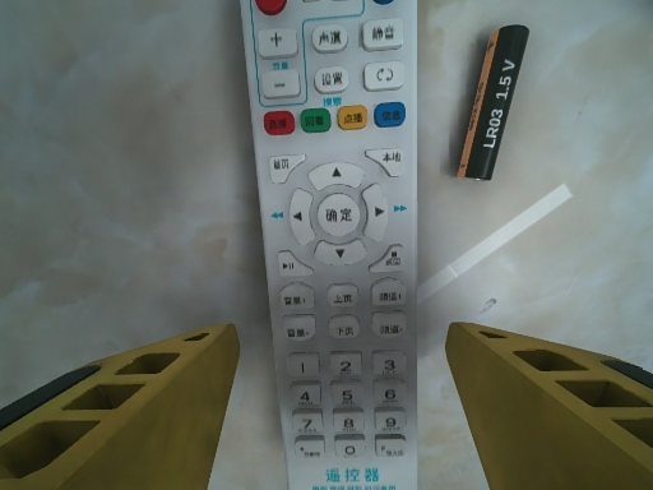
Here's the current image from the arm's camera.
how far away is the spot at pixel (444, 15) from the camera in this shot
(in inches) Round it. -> 3 in
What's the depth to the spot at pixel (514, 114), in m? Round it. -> 0.09 m
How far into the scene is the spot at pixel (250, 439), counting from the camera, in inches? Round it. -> 5 in
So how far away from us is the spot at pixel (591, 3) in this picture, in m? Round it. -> 0.08 m
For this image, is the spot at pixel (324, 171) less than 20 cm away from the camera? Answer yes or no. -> Yes
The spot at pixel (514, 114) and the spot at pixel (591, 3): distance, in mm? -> 36 mm
